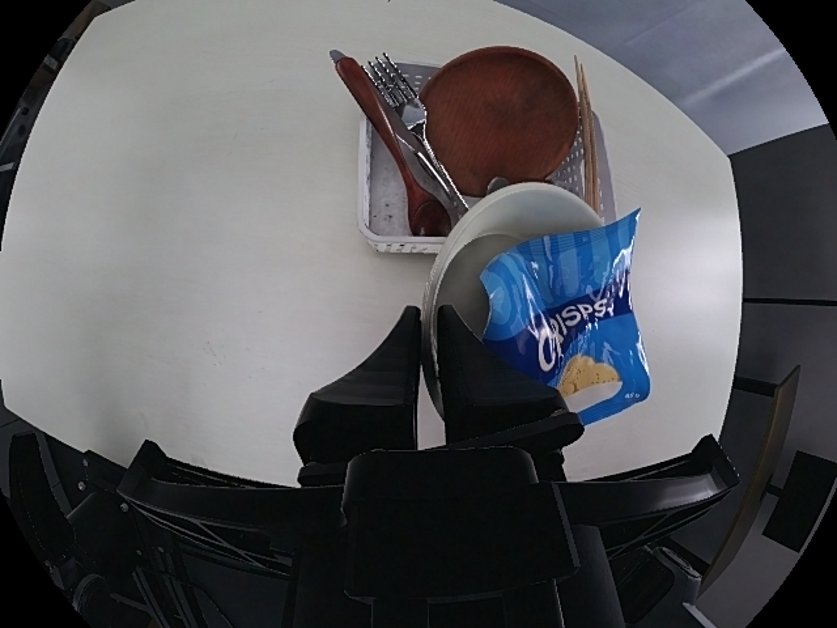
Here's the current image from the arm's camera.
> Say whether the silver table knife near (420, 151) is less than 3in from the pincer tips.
No
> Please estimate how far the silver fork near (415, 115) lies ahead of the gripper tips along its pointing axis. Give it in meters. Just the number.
0.146
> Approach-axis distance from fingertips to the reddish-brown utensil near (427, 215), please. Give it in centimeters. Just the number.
16.9
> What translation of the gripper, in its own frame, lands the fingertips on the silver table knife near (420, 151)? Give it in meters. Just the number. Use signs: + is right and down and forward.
[-0.003, -0.063, 0.142]
